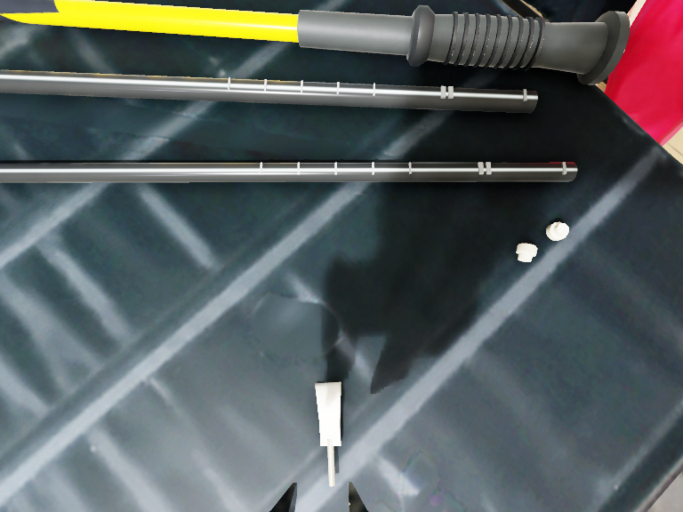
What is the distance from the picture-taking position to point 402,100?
242 mm

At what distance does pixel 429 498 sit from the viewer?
21.4 centimetres

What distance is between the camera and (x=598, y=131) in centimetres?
25.4

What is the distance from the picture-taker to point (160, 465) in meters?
0.216

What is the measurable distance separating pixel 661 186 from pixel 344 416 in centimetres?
26.9

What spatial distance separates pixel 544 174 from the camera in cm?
23.5

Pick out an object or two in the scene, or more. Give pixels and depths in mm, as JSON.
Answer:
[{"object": "white clamp lever", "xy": [333, 394], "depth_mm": 216}]

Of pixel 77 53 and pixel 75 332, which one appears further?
pixel 77 53

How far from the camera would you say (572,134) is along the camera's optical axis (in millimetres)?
253

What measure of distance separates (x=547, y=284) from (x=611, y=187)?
0.281 ft

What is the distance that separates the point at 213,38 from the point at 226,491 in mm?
308

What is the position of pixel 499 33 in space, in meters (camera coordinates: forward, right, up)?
(0.229, 0.102, 0.144)

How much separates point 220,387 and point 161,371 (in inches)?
1.53

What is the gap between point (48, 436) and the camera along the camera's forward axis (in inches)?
8.57

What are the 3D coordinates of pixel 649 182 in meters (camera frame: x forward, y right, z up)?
(0.248, 0.216, 0.051)

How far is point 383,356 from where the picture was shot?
0.746 feet

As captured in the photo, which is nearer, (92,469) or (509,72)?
(92,469)

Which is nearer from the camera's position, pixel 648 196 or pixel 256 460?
pixel 256 460
